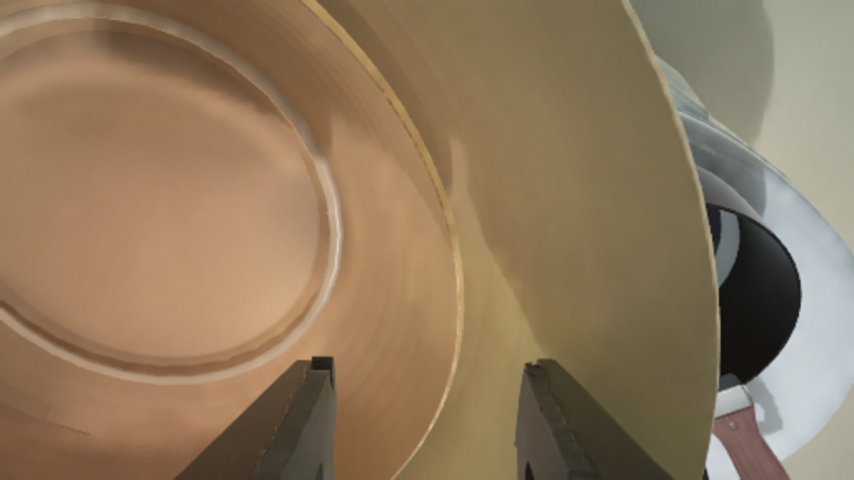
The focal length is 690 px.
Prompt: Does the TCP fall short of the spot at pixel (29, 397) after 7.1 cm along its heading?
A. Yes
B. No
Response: B.

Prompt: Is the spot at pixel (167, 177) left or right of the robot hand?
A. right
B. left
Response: B.

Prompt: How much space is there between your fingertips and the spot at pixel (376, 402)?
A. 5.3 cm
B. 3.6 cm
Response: B.

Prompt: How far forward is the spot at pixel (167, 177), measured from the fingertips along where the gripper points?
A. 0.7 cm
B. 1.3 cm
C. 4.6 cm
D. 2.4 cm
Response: C.

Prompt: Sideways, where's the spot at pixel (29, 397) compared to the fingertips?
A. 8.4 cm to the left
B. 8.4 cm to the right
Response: A.

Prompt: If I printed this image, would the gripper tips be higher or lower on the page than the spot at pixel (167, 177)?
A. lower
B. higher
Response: A.

